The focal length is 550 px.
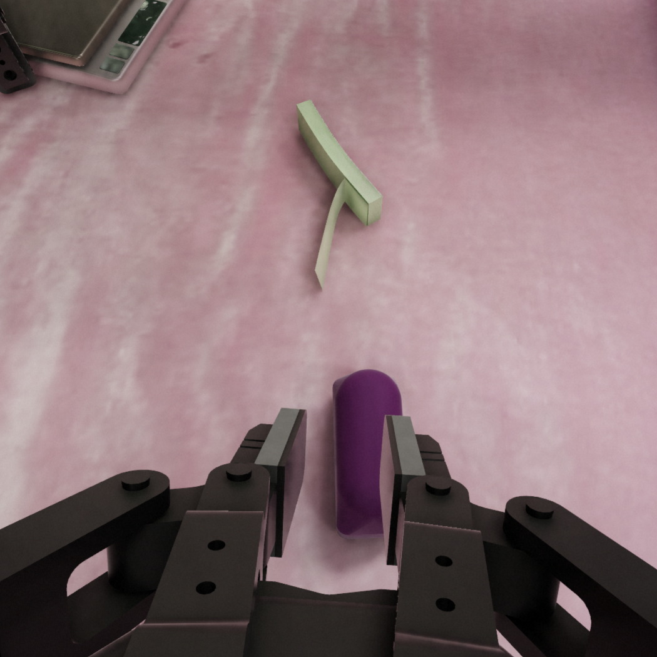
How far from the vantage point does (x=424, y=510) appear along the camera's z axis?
3.91 inches

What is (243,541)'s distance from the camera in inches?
3.15

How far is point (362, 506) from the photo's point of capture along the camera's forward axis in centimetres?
19.0

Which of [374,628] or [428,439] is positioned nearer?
[374,628]

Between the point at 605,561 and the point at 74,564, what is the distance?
8.4cm

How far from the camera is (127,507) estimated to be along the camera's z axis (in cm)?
9.7

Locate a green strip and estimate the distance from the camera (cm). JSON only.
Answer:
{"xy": [346, 195], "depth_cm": 29.1}

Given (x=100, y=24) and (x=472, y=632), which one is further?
(x=100, y=24)

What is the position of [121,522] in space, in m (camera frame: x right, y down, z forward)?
(-0.035, 0.033, 0.095)

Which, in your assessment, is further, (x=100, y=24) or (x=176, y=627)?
(x=100, y=24)

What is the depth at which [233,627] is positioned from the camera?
6.1 centimetres

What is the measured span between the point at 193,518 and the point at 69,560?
2.1 cm

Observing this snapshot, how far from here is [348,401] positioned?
0.675 ft

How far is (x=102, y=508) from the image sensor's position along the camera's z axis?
9.6 centimetres

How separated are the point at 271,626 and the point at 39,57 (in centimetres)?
36.0

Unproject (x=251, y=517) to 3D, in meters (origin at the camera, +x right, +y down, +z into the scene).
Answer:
(-0.012, 0.030, 0.086)

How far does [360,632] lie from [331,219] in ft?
0.752

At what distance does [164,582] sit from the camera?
2.79 inches
